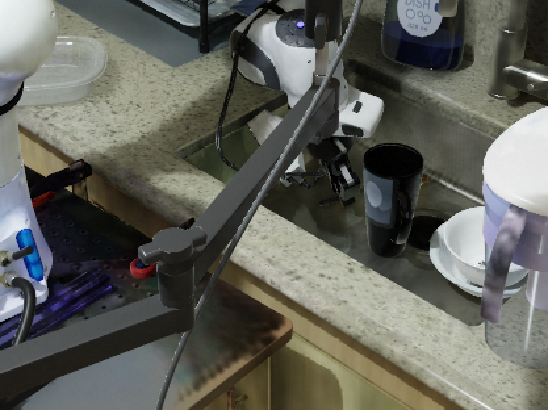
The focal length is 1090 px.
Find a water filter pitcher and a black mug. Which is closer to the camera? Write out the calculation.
Water filter pitcher: at (542, 309), depth ≈ 113.8 cm
Black mug: at (389, 216), depth ≈ 154.5 cm
Depths: 113.8 < 154.5
Closer: water filter pitcher
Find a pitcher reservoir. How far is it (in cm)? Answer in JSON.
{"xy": [521, 258], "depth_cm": 109.3}
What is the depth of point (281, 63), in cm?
146.6
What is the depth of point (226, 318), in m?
1.273
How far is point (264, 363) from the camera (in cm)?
148.2
